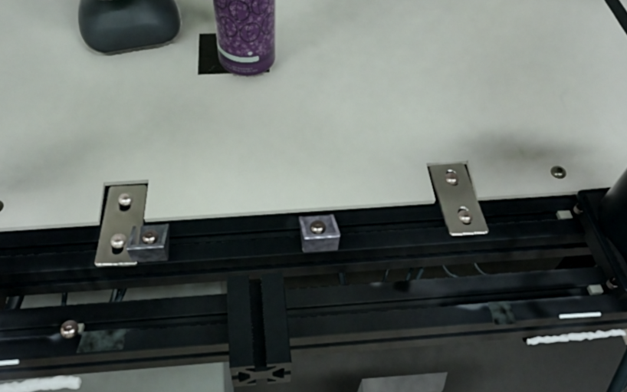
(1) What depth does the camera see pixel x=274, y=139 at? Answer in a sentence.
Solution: It's 531 mm away.
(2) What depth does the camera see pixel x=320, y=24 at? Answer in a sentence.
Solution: It's 625 mm away.
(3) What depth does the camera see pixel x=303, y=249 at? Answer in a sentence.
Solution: It's 471 mm away.
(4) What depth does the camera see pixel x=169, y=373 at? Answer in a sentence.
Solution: It's 615 mm away.
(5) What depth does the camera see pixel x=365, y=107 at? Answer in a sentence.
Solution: It's 560 mm away.
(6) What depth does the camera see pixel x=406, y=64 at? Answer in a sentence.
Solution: It's 596 mm away.
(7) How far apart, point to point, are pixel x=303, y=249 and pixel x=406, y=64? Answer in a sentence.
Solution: I'd say 238 mm.
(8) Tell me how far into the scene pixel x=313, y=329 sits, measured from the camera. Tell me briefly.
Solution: Around 436 mm.
